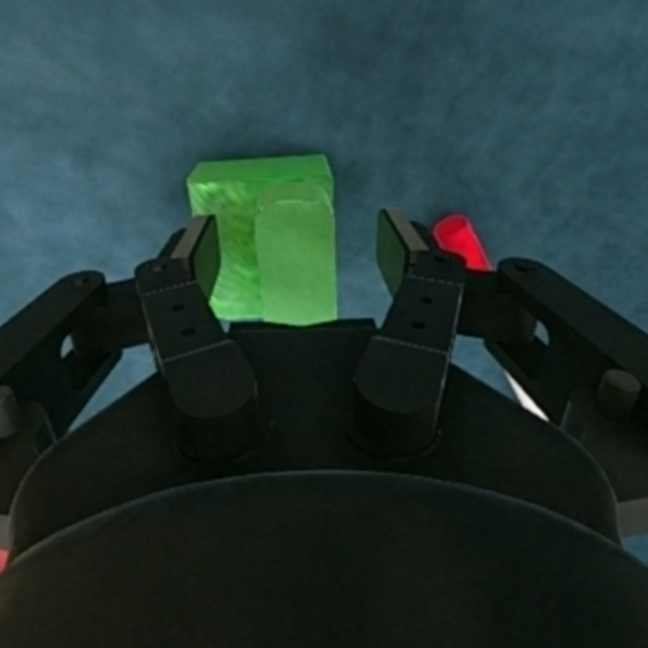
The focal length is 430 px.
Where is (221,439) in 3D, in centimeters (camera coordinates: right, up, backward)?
(-1.4, -1.5, -6.2)

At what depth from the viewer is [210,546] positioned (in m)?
0.028

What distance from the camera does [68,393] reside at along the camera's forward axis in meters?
0.095

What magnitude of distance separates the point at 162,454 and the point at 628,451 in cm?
7.1

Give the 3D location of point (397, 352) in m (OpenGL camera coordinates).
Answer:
(0.011, -0.003, -0.070)

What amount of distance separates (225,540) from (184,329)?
56mm

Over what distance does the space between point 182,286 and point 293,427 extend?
41 millimetres

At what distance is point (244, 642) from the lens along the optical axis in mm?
24

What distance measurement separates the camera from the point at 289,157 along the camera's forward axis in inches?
7.32

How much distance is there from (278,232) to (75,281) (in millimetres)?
69

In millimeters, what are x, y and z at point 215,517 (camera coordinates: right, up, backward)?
(-7, -12, -30)

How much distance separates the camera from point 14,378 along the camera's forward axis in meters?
0.078

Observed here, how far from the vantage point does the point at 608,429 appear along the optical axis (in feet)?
0.261

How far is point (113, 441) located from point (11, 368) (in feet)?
0.097

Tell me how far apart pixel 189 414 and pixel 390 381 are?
28mm

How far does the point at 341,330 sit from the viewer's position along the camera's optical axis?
0.293 ft

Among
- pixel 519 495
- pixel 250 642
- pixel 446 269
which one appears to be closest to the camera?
pixel 250 642

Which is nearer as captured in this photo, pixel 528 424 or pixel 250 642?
pixel 250 642

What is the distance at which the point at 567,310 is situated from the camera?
9.4 centimetres

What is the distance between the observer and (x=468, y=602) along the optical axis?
0.027m

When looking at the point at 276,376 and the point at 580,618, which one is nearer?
the point at 580,618

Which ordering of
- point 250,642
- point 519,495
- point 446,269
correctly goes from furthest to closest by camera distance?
point 446,269 > point 519,495 > point 250,642
